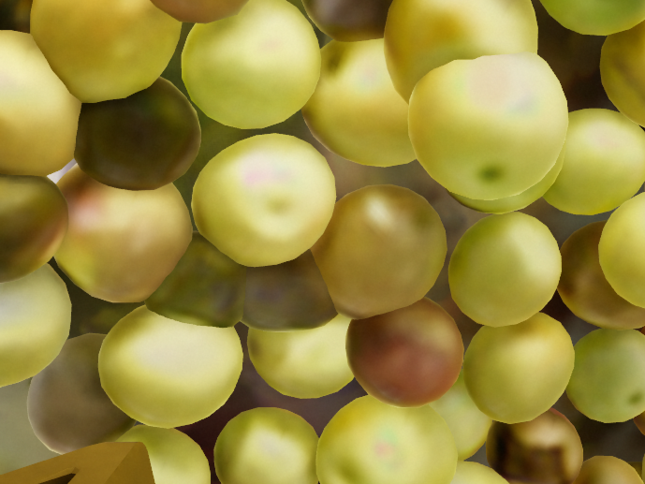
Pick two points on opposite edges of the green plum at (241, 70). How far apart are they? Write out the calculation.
Physical size ≈ 3.6 cm
Edge pixels: (190, 98), (314, 33)
Size in the image = √((314 - 190)² + (98 - 33)²) = 140 px
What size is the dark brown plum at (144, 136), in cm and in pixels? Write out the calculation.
Physical size ≈ 3.2 cm
Edge pixels: (75, 161), (198, 118)
Size in the image = √((198 - 75)² + (161 - 118)²) = 130 px
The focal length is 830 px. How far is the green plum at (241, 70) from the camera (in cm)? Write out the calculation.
Distance from the camera = focal length × physical size / size in the image = 830 × 3.6 / 140 = 21.3 cm
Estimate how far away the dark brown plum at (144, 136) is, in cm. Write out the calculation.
Distance from the camera = focal length × physical size / size in the image = 830 × 3.2 / 130 = 20.4 cm
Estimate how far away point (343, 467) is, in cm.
25.3
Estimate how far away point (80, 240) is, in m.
0.21
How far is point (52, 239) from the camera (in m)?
0.20
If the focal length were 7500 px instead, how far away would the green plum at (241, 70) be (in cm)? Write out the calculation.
Distance from the camera = focal length × physical size / size in the image = 7500 × 3.6 / 140 = 192.9 cm
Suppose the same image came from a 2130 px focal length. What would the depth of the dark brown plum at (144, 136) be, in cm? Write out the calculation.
Distance from the camera = focal length × physical size / size in the image = 2130 × 3.2 / 130 = 52.4 cm
